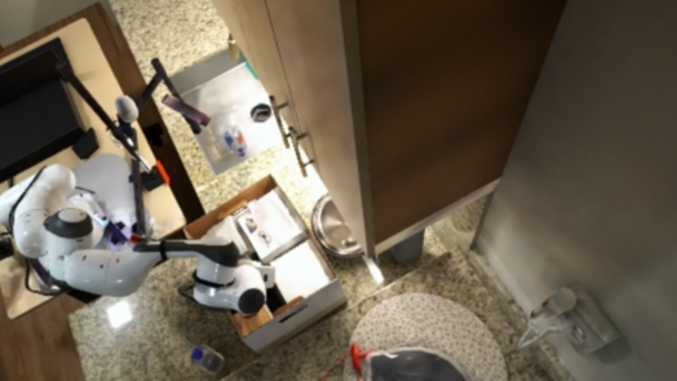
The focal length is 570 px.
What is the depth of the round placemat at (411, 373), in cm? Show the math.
Actual size ≈ 43.4 cm
Edges: (343, 373), (507, 373)
Apparent size = 507 - 343 = 164 px
Depth = focal length × actual size / apparent size = 570 × 43.4 / 164 = 150.8 cm
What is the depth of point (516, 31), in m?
0.758
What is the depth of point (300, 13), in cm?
72.1
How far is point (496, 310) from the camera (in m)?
1.596
